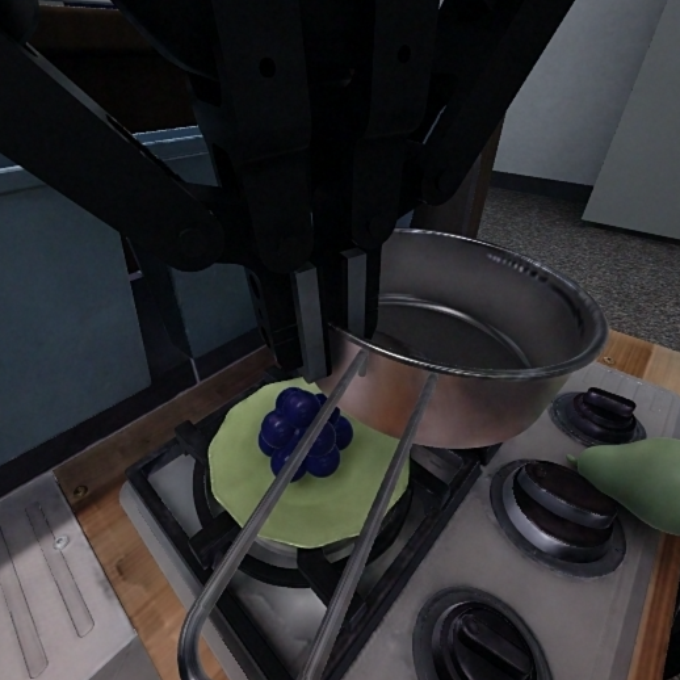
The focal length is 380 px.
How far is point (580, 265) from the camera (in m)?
1.594
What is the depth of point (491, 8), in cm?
7.7
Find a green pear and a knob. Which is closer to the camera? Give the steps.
Green pear: at (660, 474), depth ≈ 16.4 cm
Knob: at (485, 639), depth ≈ 12.9 cm
Comparison: 12.9 < 16.4
Answer: knob
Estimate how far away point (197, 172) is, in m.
0.172
